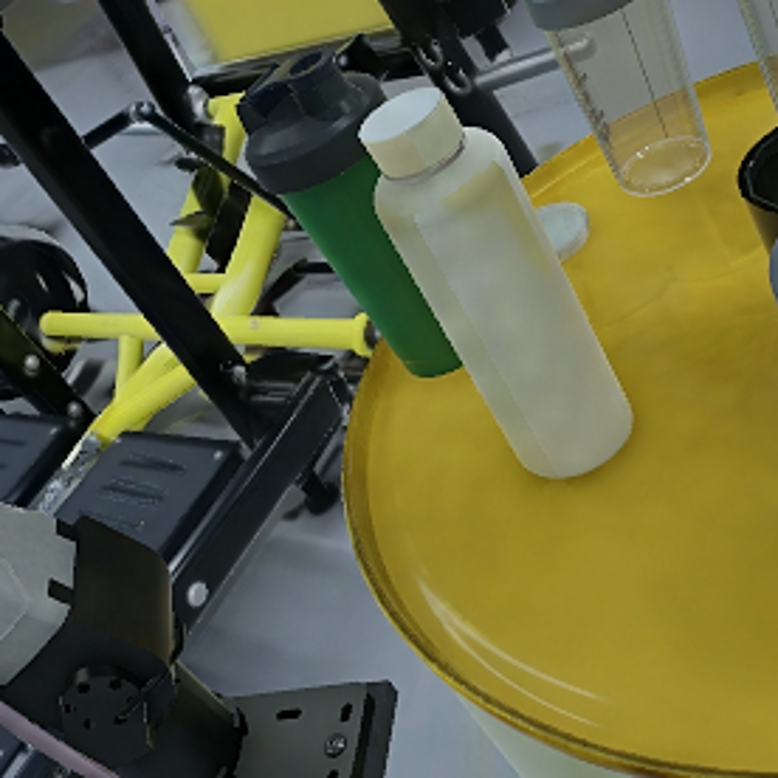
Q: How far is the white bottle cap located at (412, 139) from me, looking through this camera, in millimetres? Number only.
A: 482
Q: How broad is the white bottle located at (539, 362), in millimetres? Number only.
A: 69
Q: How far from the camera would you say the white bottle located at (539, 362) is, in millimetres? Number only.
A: 546
